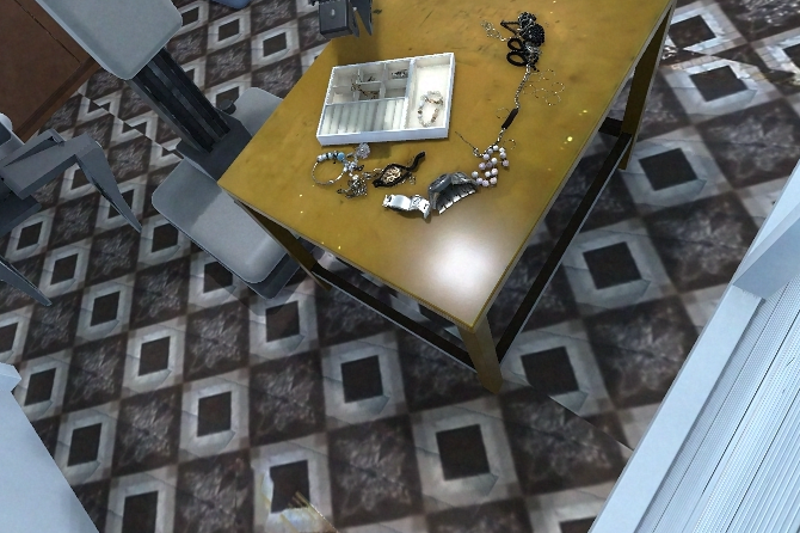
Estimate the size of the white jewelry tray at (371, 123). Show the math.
Physical span: about 22.2 cm
Opposite edges: (323, 102), (451, 95)
Span in pixels = sqrt((451 - 323)^2 + (102 - 95)^2) = 128 px
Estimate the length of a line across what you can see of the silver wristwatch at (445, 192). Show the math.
Physical span: about 12.3 cm
Opposite edges: (394, 211), (475, 181)
Span in pixels = sqrt((475 - 394)^2 + (211 - 181)^2) = 86 px
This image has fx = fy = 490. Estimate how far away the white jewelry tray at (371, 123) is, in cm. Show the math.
Distance from the camera = focal length * physical span / span in pixels = 490 * 22.2 / 128 = 85.0 cm
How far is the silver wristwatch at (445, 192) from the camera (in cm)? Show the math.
Distance from the camera = focal length * physical span / span in pixels = 490 * 12.3 / 86 = 70.1 cm
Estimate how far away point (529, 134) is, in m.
0.71
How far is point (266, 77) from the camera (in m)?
1.75
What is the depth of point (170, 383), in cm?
130.4
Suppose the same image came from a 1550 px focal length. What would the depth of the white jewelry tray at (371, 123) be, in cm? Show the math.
Distance from the camera = focal length * physical span / span in pixels = 1550 * 22.2 / 128 = 268.8 cm
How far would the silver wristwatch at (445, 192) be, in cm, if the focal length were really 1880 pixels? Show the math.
Distance from the camera = focal length * physical span / span in pixels = 1880 * 12.3 / 86 = 268.9 cm
